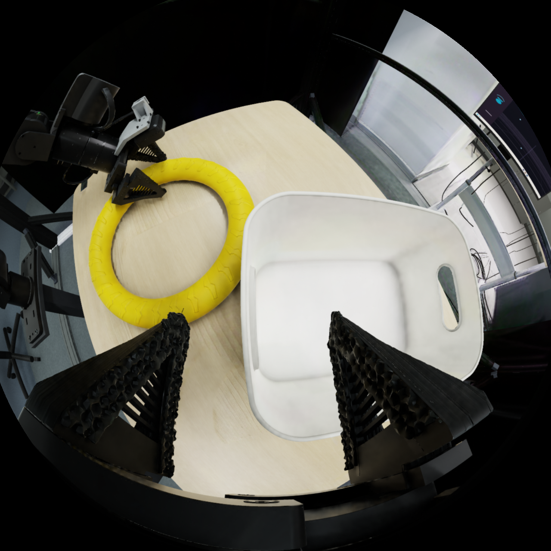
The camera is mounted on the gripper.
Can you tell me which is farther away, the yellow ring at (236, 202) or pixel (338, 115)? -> pixel (338, 115)
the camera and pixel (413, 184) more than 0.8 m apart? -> yes
